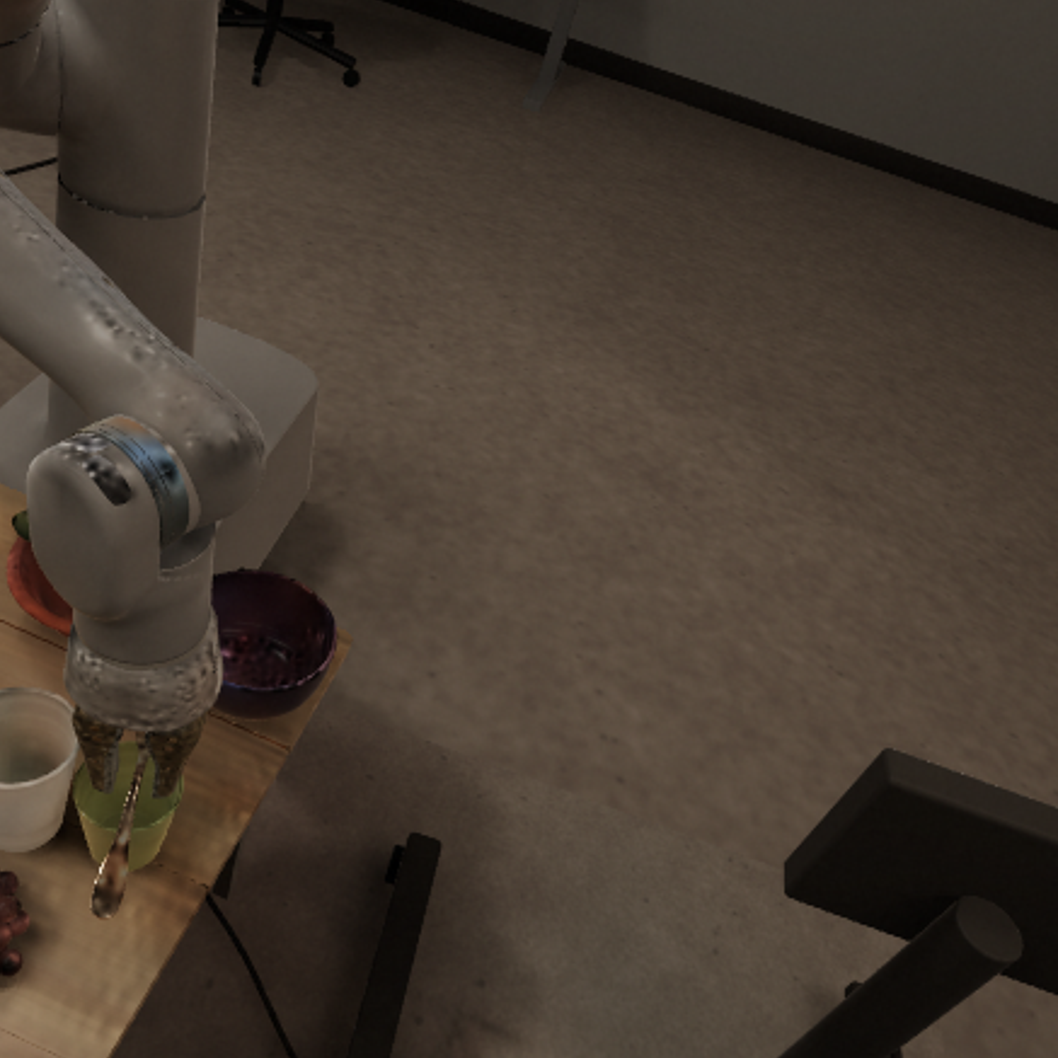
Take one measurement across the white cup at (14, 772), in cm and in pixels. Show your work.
Physical size ~ 12.4 cm
Endpoints: (14, 688), (14, 852)
Size in the image = 852 - 688 = 164 px
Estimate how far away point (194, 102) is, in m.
1.013
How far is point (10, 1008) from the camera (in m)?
0.684
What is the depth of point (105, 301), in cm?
54.8
